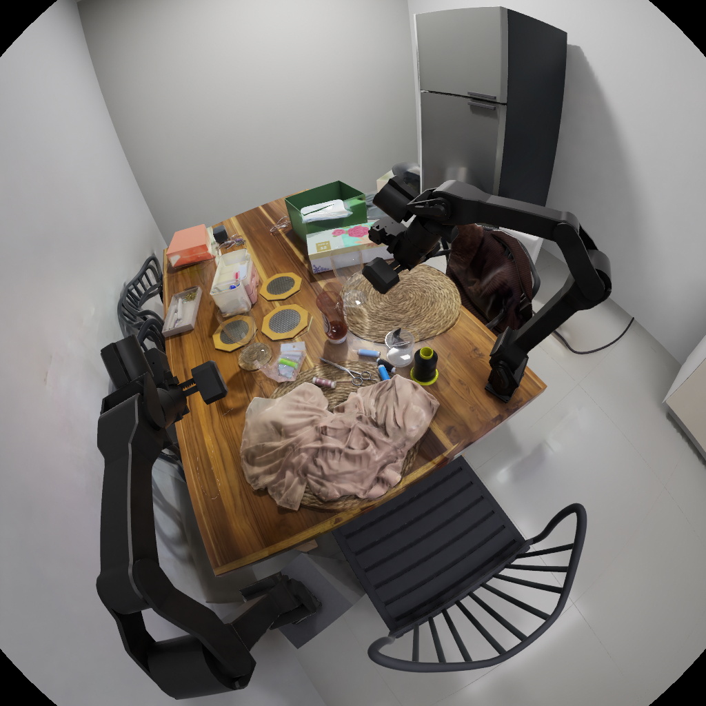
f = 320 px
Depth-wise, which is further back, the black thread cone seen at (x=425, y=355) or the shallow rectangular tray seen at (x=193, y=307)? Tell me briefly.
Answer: The shallow rectangular tray is farther.
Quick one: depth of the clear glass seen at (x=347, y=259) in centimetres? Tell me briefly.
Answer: The camera is 85.0 cm from the clear glass seen at (x=347, y=259).
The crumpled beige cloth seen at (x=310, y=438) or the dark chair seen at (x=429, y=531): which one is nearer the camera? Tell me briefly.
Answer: The crumpled beige cloth, by the look of it.
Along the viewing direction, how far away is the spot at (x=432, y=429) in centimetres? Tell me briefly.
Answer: It's roughly 63.9 cm from the lens.
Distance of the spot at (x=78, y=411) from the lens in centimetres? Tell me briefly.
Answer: It's roughly 57.1 cm from the lens.
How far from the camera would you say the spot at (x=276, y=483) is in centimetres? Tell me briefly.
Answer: About 58.8 cm.
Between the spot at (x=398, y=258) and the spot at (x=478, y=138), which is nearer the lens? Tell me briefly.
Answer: Should be the spot at (x=398, y=258).
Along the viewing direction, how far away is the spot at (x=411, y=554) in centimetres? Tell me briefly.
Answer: Around 72.1 cm.
